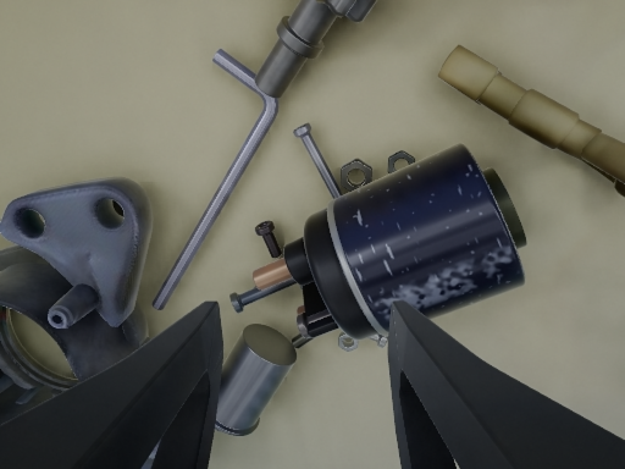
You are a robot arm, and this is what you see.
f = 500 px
Compare the depth of the brown stepped rod at pixel column 554, row 126 and the grey solenoid plunger at pixel column 239, row 378; which is closer to the camera? Reply in plain English.
The brown stepped rod is closer to the camera.

Compare the depth of the dark solenoid at pixel column 442, row 230 and the spot at pixel column 34, row 310; which is closer to the camera? Reply in plain English.
The dark solenoid at pixel column 442, row 230 is closer to the camera.

Compare the depth of the spot at pixel column 482, row 15 and the spot at pixel column 137, row 148; which is closer to the camera? Reply in plain English.
The spot at pixel column 482, row 15 is closer to the camera.

Compare the depth of the spot at pixel column 205, row 115 and the spot at pixel column 386, row 299; which is closer to the camera? Reply in plain English.
The spot at pixel column 386, row 299 is closer to the camera.

